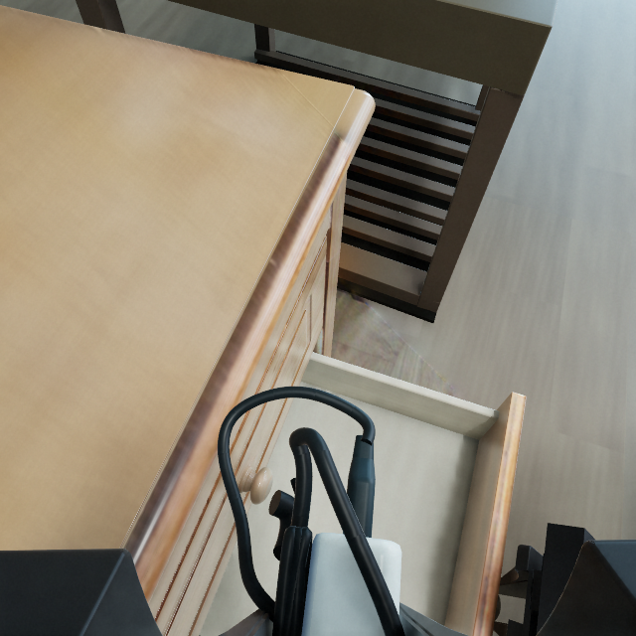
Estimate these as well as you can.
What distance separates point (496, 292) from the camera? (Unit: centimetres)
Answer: 91.6
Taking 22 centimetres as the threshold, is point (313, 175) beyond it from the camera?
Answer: Yes.
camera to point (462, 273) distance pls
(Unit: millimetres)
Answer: 936
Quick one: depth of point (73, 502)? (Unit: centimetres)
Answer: 21.3
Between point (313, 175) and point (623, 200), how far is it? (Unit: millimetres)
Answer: 962
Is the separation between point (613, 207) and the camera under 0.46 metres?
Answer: No.
